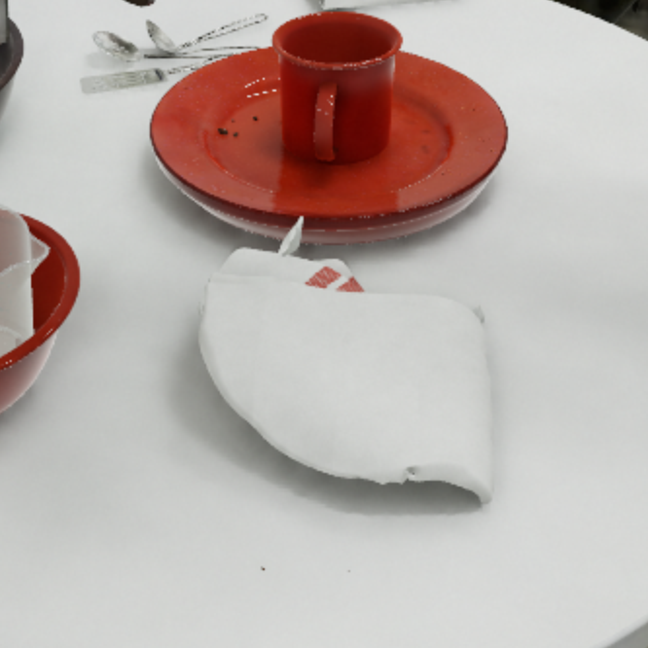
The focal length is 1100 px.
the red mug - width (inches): 3.1
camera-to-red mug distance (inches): 29.0
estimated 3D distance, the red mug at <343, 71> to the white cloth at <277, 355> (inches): 9.6
